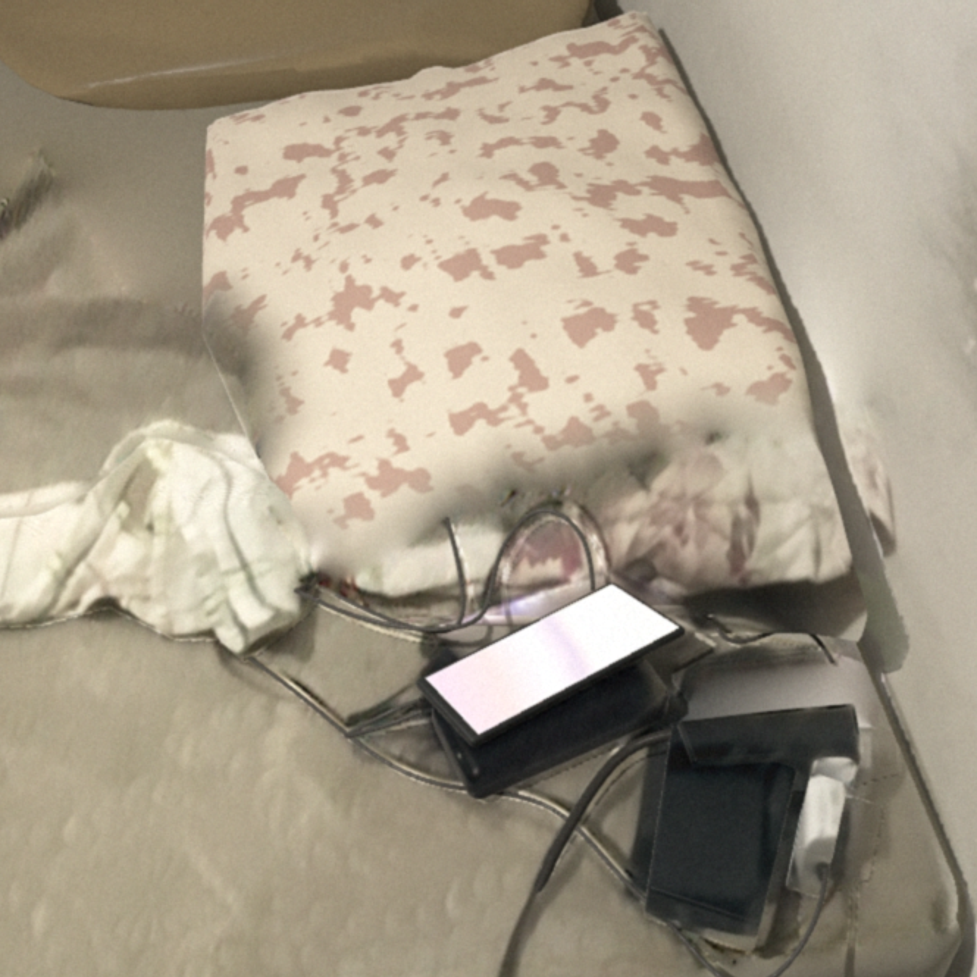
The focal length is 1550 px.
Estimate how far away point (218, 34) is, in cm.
153.0
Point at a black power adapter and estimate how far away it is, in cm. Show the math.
Location: (720, 873)
Edges: (735, 947), (771, 711)
Size in pixels = √((771 − 735)² + (947 − 711)²) = 239 px
Actual size ≈ 14.8 cm
Depth = focal length × actual size ÷ size in pixels = 1550 × 14.8 ÷ 239 = 96.0 cm
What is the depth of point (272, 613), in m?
1.05
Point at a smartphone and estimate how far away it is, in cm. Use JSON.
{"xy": [528, 686], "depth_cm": 97.4}
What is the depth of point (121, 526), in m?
1.09
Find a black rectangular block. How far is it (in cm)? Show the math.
Location: (631, 689)
Edges: (448, 755), (668, 702)
Size in pixels = √((668 − 448)² + (755 − 702)²) = 226 px
Actual size ≈ 14.4 cm
Depth = focal length × actual size ÷ size in pixels = 1550 × 14.4 ÷ 226 = 98.8 cm
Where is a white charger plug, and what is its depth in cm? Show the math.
Location: (816, 841)
Edges: (804, 893), (828, 777)
Size in pixels = √((828 − 804)² + (893 − 777)²) = 118 px
Actual size ≈ 7.0 cm
Depth = focal length × actual size ÷ size in pixels = 1550 × 7.0 ÷ 118 = 91.9 cm
